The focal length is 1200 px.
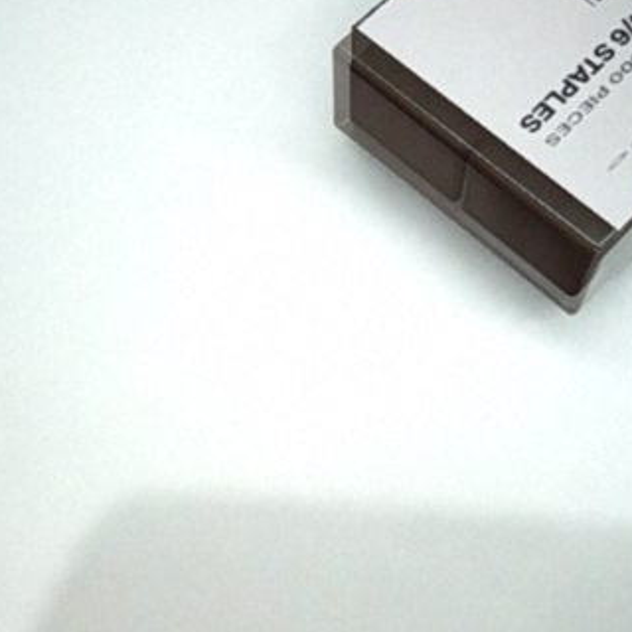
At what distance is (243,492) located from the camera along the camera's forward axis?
13.1 cm

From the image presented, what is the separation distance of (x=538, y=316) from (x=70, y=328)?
54 mm

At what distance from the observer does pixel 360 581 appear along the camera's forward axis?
0.13m

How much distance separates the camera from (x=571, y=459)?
13.2 cm

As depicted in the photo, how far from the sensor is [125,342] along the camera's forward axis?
0.456ft

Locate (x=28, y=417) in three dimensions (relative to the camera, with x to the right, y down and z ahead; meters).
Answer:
(-0.032, 0.011, 0.136)

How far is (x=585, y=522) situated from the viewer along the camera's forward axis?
0.13m

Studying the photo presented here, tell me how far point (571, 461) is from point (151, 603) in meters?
0.05

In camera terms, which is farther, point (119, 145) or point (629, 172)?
point (119, 145)

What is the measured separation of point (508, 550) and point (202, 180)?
0.189 ft

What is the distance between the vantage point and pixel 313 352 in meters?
0.14

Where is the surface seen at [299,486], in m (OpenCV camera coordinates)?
(-0.002, 0.019, 0.132)

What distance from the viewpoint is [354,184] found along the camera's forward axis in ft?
0.48

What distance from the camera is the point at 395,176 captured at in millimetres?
147

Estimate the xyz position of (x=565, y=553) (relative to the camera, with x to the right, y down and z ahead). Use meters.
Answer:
(0.027, 0.026, 0.128)

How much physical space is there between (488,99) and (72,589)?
0.07 metres

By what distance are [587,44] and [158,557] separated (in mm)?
74

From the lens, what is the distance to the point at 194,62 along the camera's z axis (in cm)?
15.5
